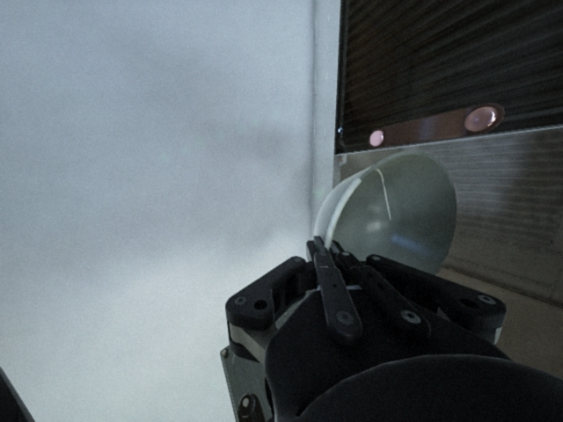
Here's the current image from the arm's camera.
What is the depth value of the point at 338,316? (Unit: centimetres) ~6.2 centimeters
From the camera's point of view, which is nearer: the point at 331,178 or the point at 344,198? the point at 344,198
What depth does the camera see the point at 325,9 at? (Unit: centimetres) ~22.0 centimeters
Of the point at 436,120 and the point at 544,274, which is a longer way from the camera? the point at 544,274
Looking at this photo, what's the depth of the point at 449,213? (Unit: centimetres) ~19.2 centimeters
